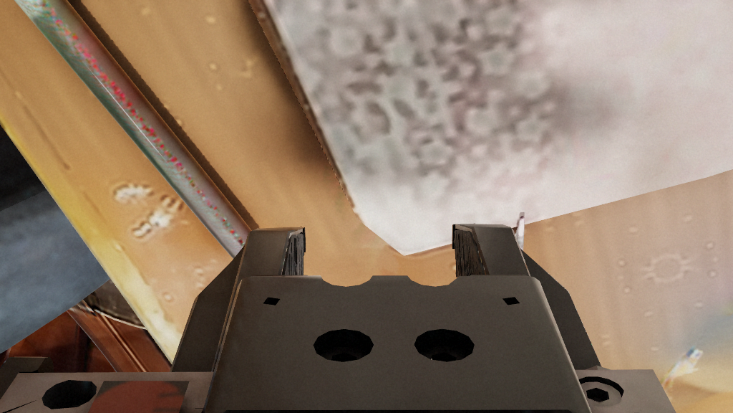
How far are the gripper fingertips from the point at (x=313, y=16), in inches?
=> 2.1 inches
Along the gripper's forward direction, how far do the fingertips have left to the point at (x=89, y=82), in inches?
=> 0.8 inches
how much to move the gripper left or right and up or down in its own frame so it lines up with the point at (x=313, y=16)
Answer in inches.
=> left by 0.5 inches and up by 1.8 inches
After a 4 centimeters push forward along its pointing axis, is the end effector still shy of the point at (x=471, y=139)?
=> no
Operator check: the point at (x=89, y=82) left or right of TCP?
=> left
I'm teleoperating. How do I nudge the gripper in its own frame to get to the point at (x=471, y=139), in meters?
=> right by 0.024 meters, up by 0.016 meters and forward by 0.028 meters
